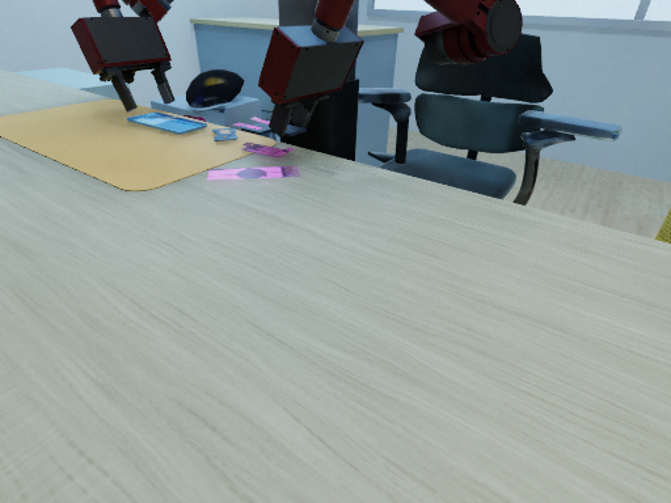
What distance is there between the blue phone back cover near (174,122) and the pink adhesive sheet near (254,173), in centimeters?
33.0 cm.
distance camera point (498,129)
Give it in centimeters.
140.8 cm.
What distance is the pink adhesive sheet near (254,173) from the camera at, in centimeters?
59.2 cm.
